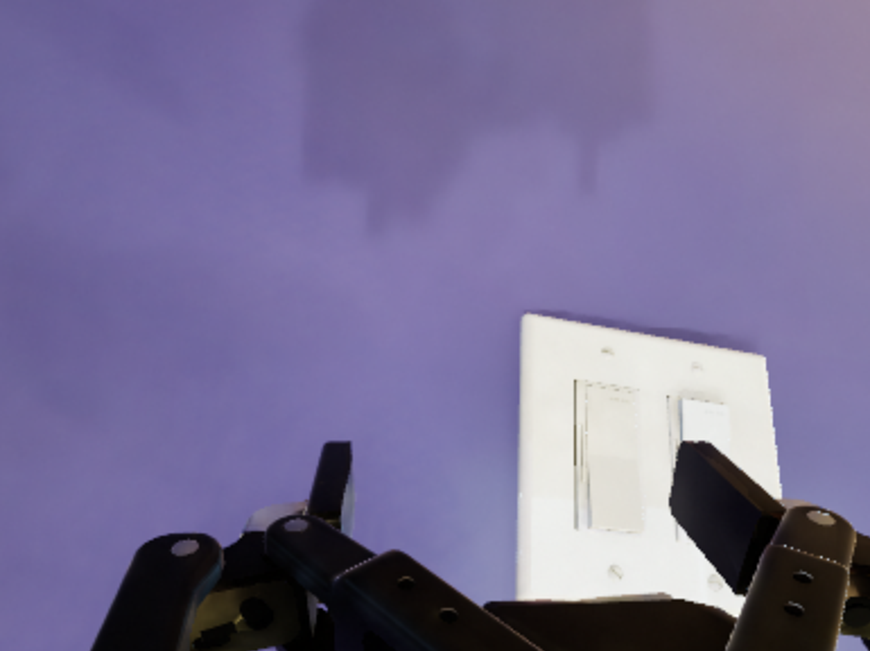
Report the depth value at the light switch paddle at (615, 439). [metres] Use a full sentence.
Along the camera's viewing axis, the light switch paddle at (615, 439) is 0.263 m out.
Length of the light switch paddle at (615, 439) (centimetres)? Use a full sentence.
In the real world, the longest dimension of the light switch paddle at (615, 439) is about 6.3 cm.
